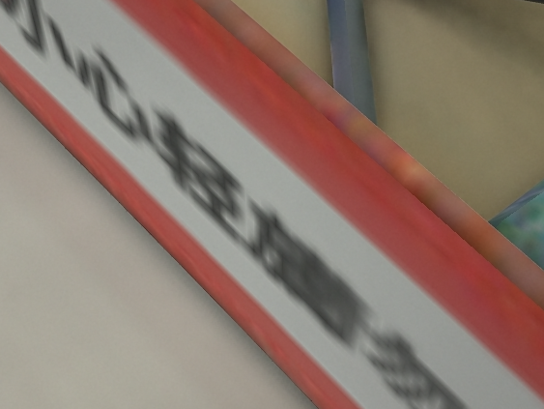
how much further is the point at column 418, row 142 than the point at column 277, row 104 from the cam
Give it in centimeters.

6.9 cm

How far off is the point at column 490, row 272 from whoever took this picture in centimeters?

7.7 cm

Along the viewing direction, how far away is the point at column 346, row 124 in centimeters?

8.3 cm

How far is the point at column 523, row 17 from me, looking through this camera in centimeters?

17.7 cm

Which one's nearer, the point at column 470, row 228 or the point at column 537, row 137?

the point at column 470, row 228

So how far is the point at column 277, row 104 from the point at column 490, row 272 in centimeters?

3.1 cm

